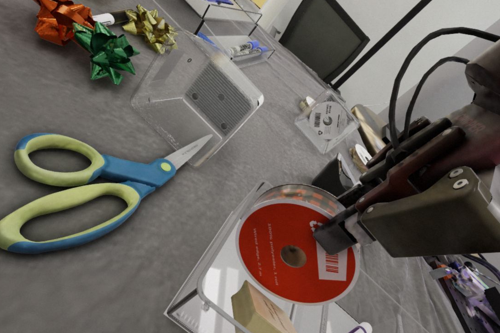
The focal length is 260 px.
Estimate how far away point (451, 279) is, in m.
0.597
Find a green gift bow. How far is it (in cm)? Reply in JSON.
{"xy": [103, 46], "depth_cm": 24.1}
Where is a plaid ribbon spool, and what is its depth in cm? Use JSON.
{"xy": [289, 251], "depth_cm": 21.4}
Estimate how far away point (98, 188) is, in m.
0.185
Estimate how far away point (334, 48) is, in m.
1.506
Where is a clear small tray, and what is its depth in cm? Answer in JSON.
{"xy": [191, 67], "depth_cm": 29.1}
